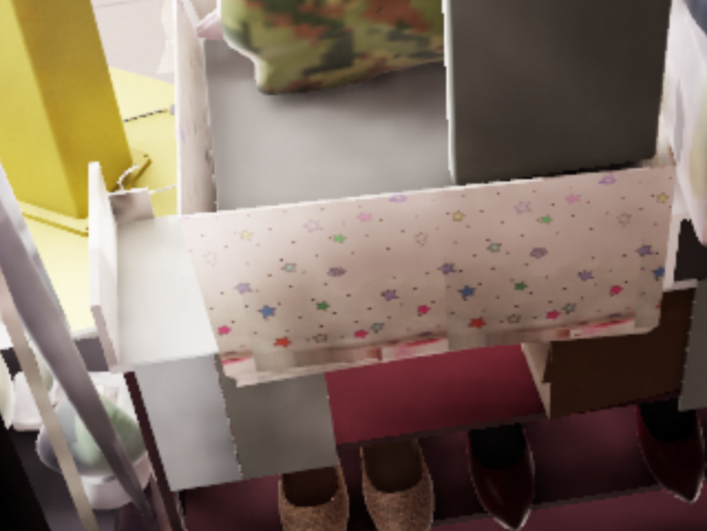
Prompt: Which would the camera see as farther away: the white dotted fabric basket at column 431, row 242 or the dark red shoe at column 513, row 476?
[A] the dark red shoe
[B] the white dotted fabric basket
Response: A

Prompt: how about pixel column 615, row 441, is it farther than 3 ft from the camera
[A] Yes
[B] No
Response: A

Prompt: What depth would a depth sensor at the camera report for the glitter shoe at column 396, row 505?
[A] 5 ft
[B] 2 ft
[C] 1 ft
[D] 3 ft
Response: A

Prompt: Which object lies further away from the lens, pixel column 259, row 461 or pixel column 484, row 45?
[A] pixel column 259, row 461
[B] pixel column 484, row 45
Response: A

